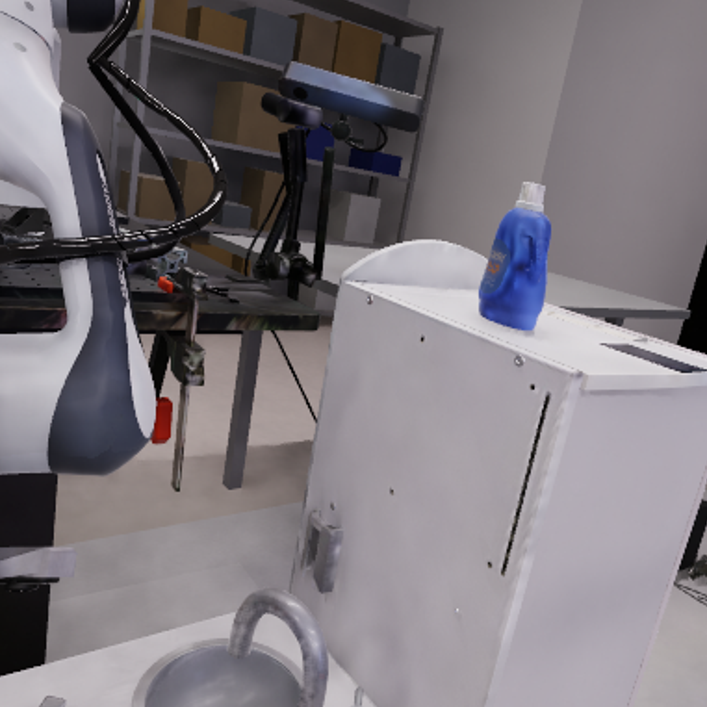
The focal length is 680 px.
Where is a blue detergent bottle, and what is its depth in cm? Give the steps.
Pixel: (518, 273)
Edge pixels: (504, 326), (530, 209)
Apparent size = sqrt((530 - 504)^2 + (326 - 209)^2) = 120 px
Real size ≈ 10.4 cm
Depth = focal length * real size / apparent size = 680 * 10.4 / 120 = 58.9 cm
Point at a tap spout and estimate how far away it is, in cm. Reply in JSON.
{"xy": [288, 615], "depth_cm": 51.3}
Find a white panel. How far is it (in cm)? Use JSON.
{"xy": [453, 271], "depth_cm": 78.1}
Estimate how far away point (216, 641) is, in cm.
69.7
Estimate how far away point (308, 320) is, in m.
0.841
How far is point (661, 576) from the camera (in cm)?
66.7
